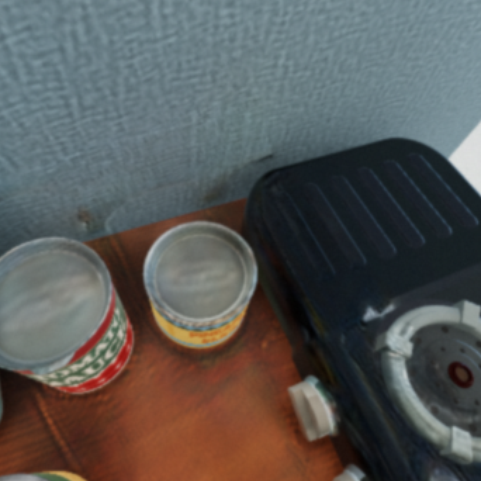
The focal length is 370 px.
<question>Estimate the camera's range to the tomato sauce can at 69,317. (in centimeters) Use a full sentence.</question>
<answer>The range from the camera to the tomato sauce can at 69,317 is 17.7 centimeters.</answer>
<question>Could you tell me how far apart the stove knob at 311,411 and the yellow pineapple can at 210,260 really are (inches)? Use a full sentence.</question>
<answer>Going straight from the stove knob at 311,411 to the yellow pineapple can at 210,260 covers 4.0 inches.</answer>
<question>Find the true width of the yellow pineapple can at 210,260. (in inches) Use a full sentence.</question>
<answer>From the image, the width of the yellow pineapple can at 210,260 is estimated at 2.5 inches.</answer>
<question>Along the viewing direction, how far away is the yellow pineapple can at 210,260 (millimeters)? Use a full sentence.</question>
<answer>From where the picture was taken, the yellow pineapple can at 210,260 is about 227 millimeters away.</answer>
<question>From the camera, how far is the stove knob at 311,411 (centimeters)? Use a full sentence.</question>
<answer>From the viewpoint of this photo, the stove knob at 311,411 is 20.3 centimeters away.</answer>
